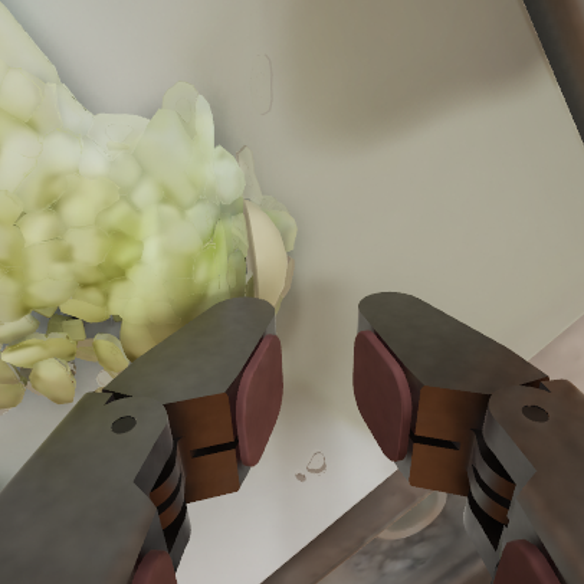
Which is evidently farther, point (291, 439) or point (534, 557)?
point (291, 439)

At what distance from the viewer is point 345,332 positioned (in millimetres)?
206

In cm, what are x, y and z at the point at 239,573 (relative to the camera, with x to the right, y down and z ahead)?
(-3.1, 16.9, 26.4)

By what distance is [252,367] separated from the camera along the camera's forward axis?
0.362 ft

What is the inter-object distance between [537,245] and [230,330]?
0.162m

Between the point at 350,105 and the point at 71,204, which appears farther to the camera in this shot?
the point at 350,105

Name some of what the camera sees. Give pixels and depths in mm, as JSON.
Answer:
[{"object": "cream curved slice", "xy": [263, 256], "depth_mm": 158}]

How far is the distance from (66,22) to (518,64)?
15.7cm

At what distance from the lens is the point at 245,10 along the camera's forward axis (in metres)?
0.141

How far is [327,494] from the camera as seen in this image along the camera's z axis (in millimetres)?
252

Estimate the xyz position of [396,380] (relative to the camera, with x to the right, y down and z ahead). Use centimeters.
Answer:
(2.5, 2.1, 10.7)

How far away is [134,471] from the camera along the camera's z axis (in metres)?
0.079

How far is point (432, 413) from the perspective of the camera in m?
0.103

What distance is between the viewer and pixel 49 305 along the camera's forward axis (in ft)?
0.479

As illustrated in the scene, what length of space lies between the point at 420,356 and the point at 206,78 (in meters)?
0.111

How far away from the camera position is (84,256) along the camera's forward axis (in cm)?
13.7

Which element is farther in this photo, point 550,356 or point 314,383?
point 550,356

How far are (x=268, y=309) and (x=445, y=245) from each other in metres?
0.103
